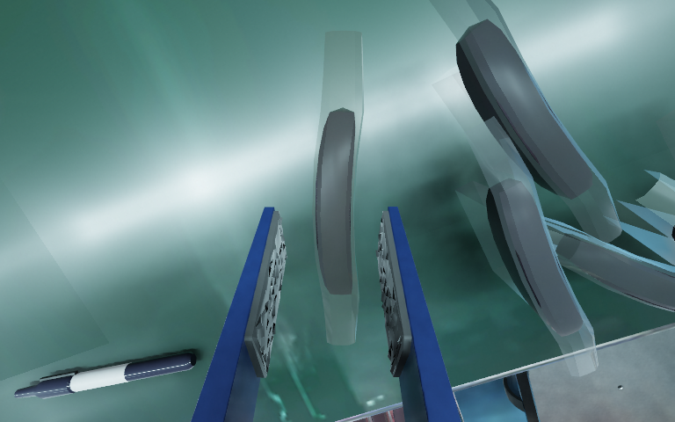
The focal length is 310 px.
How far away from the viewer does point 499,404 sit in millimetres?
1181

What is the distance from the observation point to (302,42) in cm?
17.4

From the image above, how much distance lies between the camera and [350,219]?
133 millimetres

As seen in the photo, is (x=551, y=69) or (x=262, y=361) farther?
(x=551, y=69)

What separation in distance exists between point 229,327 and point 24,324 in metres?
0.25

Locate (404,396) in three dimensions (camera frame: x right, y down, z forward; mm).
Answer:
(19, 52, 88)

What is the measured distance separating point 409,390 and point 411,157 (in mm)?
137

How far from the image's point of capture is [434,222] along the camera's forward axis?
201mm

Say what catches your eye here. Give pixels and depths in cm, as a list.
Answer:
- dark marker pen (48, 386): 22.3 cm

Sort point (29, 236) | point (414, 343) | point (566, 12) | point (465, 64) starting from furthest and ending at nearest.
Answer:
1. point (29, 236)
2. point (566, 12)
3. point (465, 64)
4. point (414, 343)

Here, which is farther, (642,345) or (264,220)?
(642,345)

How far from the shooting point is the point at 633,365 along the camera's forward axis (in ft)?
2.31

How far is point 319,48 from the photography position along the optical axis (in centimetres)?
17.5

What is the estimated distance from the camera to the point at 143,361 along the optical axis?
0.735 ft

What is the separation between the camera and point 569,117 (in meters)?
0.18

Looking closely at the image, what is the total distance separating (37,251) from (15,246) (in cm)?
1.4

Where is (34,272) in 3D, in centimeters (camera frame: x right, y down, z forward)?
(-20.7, 4.2, 21.3)

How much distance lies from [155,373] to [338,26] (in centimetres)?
25.6
